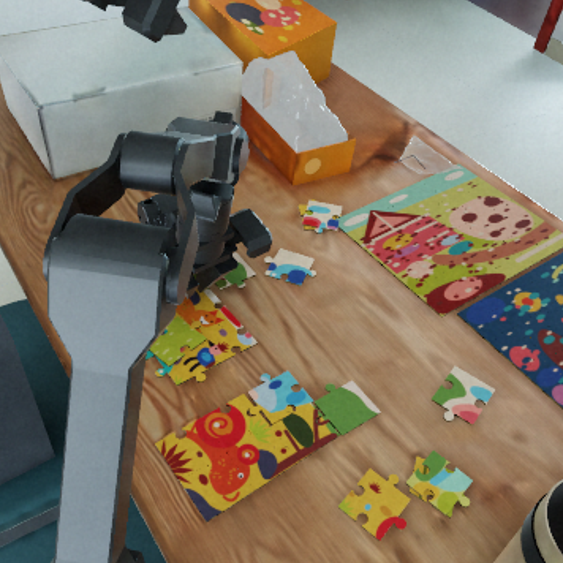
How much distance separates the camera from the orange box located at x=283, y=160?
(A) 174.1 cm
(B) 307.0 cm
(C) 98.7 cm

(C) 98.7 cm

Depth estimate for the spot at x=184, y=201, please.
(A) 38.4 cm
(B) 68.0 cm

(A) 38.4 cm

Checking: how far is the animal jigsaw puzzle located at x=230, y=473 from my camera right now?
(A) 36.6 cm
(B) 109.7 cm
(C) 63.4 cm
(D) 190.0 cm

(C) 63.4 cm

